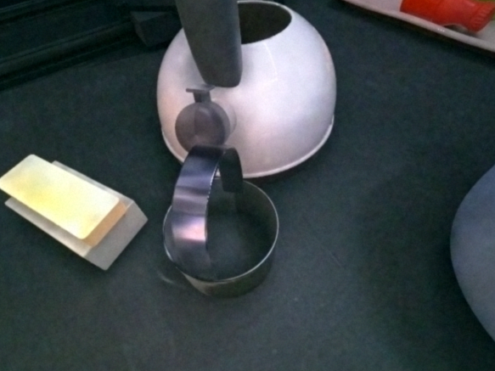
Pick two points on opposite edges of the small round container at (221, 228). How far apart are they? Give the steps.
Physical span ≈ 6.0 cm
Edges: (202, 292), (241, 167)
Apparent span = sqrt((241 - 202)^2 + (292 - 167)^2) = 131 px
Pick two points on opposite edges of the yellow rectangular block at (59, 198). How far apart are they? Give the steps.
Physical span ≈ 2.7 cm
Edges: (47, 218), (74, 175)
Apparent span = sqrt((74 - 47)^2 + (218 - 175)^2) = 51 px
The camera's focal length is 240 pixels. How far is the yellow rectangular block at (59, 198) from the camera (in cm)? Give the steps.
Depth = focal length * physical span / apparent span = 240 * 2.7 / 51 = 12.7 cm
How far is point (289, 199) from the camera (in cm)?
15.1
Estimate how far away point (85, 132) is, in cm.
20.4
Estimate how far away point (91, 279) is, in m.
0.135
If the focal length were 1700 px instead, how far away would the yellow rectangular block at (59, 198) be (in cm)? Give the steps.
Depth = focal length * physical span / apparent span = 1700 * 2.7 / 51 = 90.0 cm
